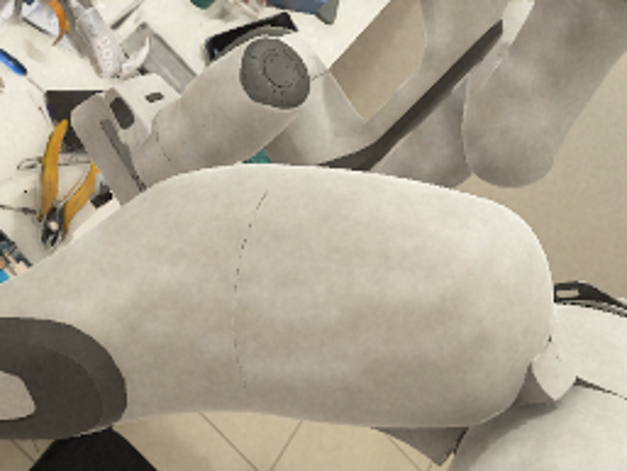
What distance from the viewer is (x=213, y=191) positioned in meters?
0.456

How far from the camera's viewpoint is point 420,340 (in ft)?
1.321

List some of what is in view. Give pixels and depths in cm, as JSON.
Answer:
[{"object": "glue tube", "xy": [103, 35], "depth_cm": 130.0}]

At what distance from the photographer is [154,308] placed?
1.438 feet

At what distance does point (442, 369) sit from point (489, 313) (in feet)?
0.089

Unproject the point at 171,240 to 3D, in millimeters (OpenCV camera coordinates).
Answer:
(-58, 2, 444)

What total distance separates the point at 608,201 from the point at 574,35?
152.6 centimetres

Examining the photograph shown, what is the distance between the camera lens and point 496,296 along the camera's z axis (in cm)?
40.3

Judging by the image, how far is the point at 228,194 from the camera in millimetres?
451

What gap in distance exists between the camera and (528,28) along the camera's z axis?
1.136 metres

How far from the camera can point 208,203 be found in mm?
450

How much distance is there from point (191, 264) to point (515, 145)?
29.62 inches

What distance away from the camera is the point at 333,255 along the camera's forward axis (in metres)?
0.416

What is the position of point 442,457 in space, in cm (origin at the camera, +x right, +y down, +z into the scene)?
(5.4, 9.3, 45.6)

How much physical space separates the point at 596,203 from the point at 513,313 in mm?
2252
